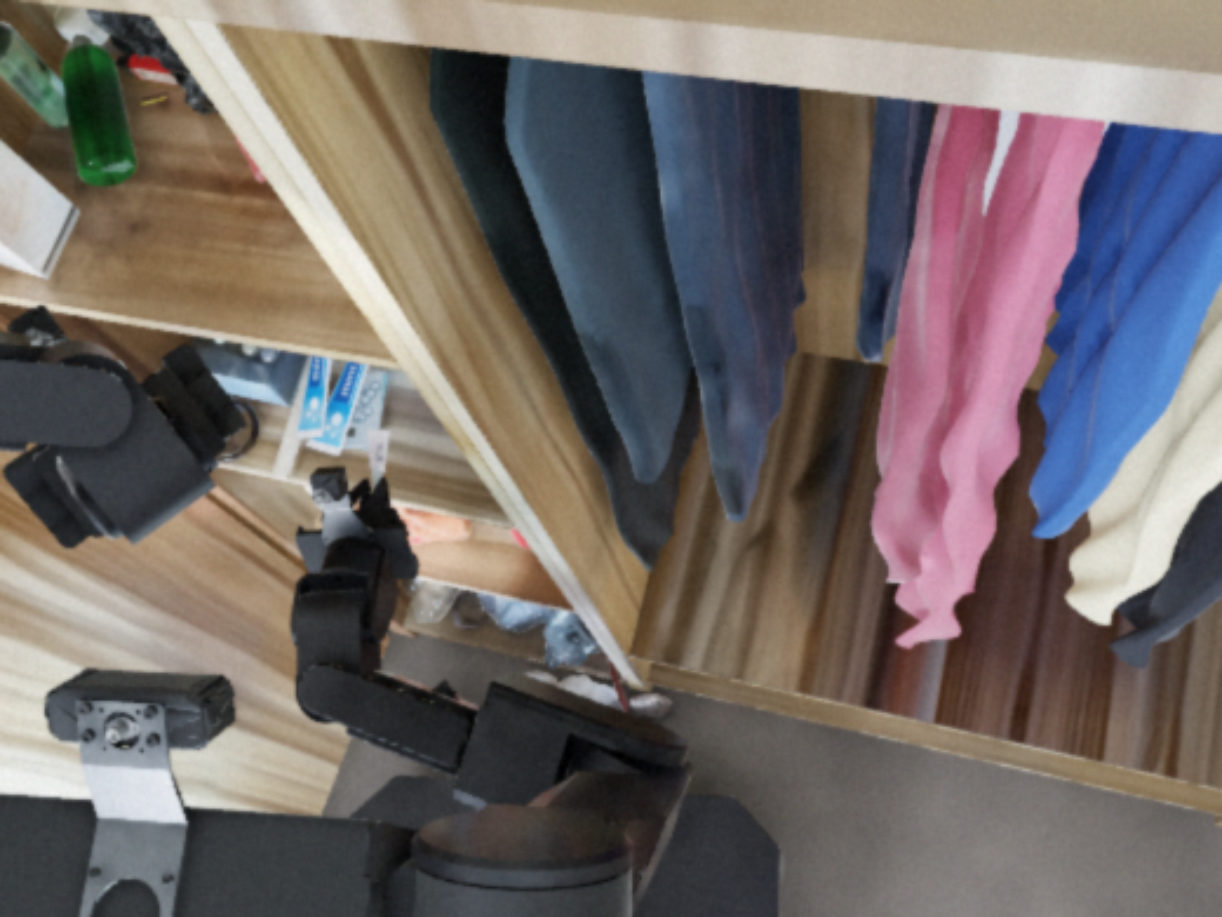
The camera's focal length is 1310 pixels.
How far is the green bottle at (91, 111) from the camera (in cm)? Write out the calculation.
Real size ≈ 4.3 cm
Opposite edges: (68, 116), (124, 104)
Apparent size = √((124 - 68)² + (116 - 104)²) = 57 px
Distance from the camera = focal length × real size / apparent size = 1310 × 4.3 / 57 = 98.8 cm
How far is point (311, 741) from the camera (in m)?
1.93
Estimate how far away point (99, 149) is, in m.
1.00
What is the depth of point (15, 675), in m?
1.22
